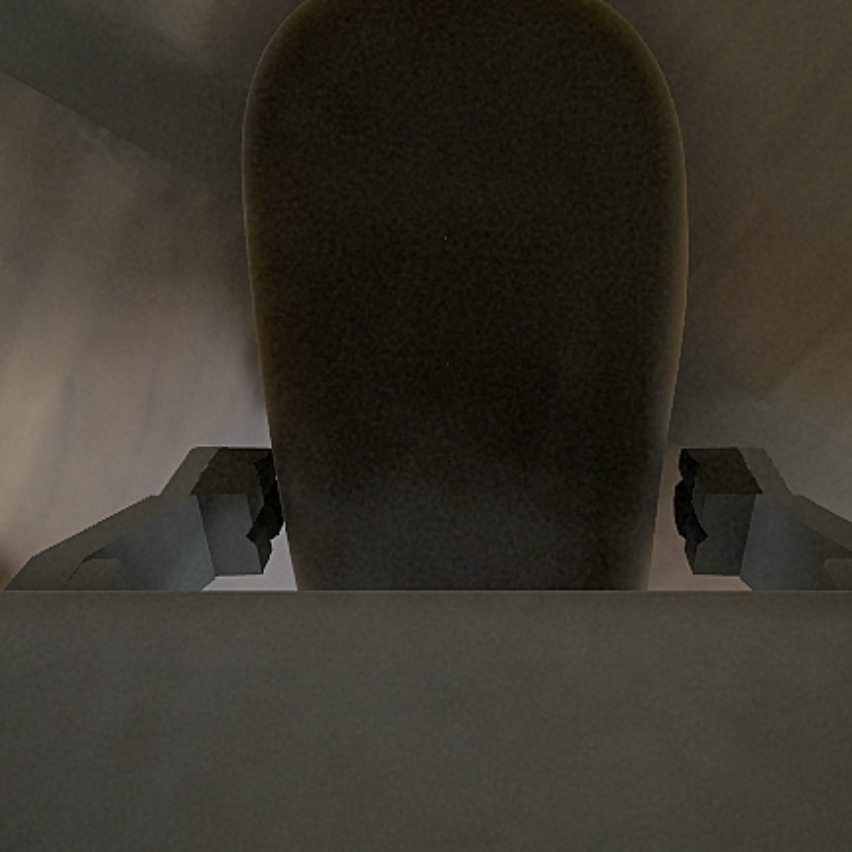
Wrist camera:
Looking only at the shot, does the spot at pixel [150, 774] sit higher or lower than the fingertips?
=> lower
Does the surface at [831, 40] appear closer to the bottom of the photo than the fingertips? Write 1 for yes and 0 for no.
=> 0
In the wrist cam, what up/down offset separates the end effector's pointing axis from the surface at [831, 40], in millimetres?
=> up 76mm
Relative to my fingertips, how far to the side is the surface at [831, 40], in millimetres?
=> right 59mm
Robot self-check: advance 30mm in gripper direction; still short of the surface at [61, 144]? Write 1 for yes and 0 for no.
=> 0
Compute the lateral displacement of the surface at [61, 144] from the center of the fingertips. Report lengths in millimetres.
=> left 73mm
